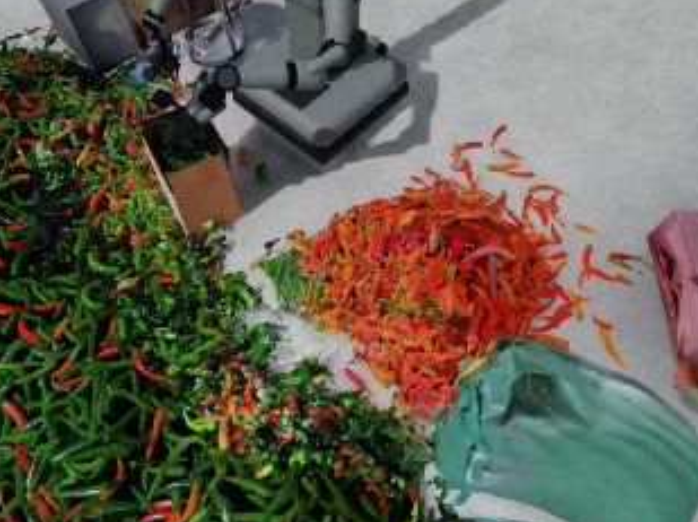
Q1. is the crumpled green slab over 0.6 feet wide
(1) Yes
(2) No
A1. 1

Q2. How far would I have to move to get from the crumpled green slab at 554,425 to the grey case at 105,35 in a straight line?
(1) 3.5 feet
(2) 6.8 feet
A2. 2

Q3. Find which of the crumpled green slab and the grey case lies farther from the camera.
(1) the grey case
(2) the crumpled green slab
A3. 1

